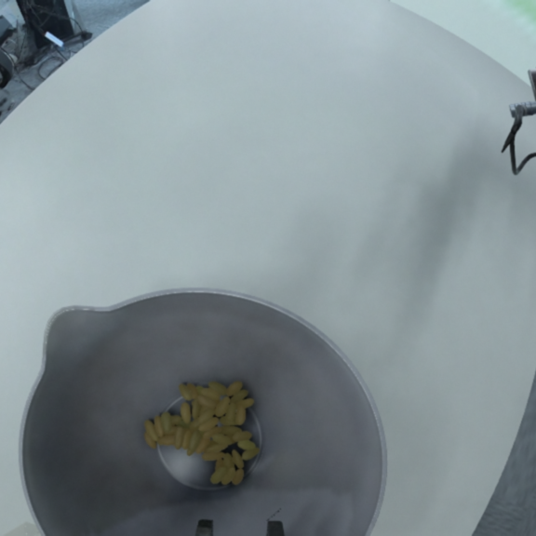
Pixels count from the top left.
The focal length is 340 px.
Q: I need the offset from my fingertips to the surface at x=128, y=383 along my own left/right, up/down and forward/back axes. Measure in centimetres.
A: left: 8.8 / up: 6.2 / forward: 9.9
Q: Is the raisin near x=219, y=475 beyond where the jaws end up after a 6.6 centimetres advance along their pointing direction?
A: yes
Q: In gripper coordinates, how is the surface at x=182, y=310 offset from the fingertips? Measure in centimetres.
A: left: 3.5 / up: 12.3 / forward: 4.6
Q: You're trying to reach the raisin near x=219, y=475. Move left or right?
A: left
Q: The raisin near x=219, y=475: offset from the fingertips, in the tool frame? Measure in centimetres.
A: left: 1.8 / down: 2.1 / forward: 10.7
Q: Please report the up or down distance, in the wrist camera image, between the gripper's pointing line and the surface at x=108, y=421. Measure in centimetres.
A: up: 3.1
